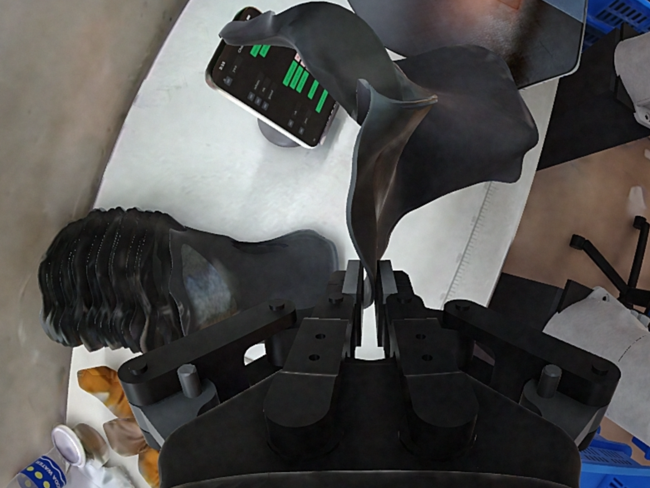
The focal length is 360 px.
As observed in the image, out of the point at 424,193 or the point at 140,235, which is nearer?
the point at 424,193

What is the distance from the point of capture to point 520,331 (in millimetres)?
89

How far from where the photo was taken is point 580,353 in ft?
0.243

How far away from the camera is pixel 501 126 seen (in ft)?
0.626

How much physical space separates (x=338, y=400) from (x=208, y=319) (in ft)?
0.909

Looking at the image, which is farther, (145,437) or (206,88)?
(206,88)

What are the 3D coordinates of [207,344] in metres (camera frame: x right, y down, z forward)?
(-0.032, 0.027, 0.092)

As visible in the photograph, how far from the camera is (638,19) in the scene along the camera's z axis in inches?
16.60

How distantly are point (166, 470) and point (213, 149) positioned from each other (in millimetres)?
424

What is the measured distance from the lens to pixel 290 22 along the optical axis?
125 millimetres

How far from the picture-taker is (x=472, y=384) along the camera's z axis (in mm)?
73

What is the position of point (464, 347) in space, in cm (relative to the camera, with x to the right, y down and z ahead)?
(4.3, 3.3, 10.4)

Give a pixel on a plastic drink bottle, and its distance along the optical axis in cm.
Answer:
(51, 476), 38.5 cm

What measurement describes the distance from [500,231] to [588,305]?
0.534ft

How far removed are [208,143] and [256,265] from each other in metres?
0.167

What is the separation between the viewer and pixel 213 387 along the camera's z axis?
0.282ft

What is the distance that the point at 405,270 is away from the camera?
0.422 metres

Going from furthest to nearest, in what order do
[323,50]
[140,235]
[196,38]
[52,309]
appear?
1. [196,38]
2. [140,235]
3. [52,309]
4. [323,50]
